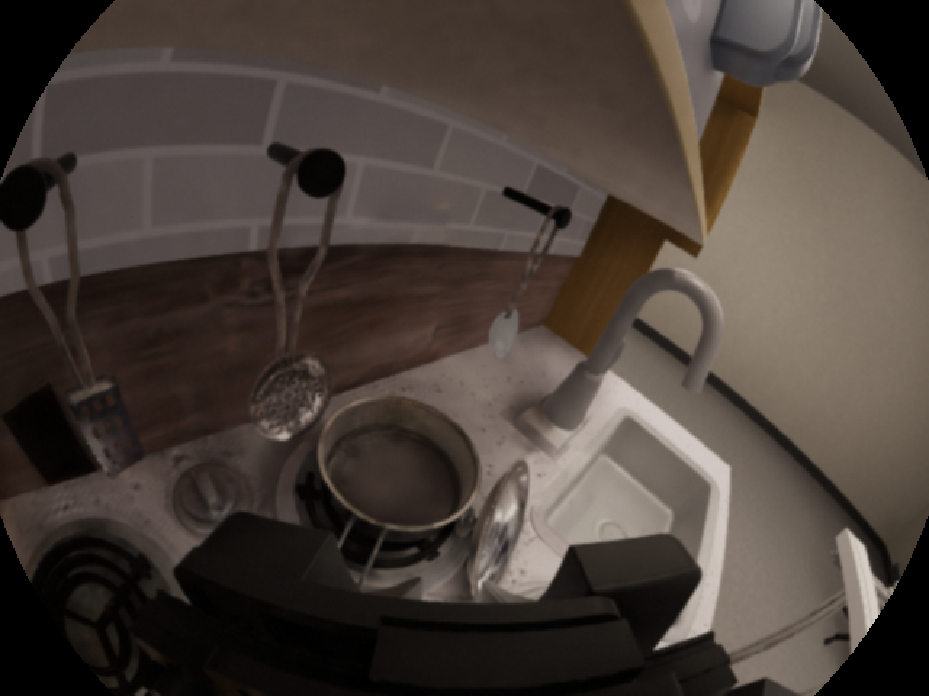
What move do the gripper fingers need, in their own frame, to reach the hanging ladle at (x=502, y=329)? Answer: Right by 0.039 m, up by 0.087 m, forward by 0.210 m.
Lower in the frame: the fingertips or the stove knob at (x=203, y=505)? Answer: The fingertips.
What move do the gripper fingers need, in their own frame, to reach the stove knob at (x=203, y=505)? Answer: Left by 0.145 m, up by 0.014 m, forward by 0.015 m.
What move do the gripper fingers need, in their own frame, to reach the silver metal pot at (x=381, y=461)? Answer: Left by 0.050 m, up by 0.017 m, forward by 0.086 m.
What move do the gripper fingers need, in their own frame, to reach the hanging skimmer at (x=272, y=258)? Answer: Left by 0.066 m, up by 0.141 m, forward by 0.008 m.
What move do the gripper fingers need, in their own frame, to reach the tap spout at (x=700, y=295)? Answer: Right by 0.184 m, up by 0.129 m, forward by 0.115 m.
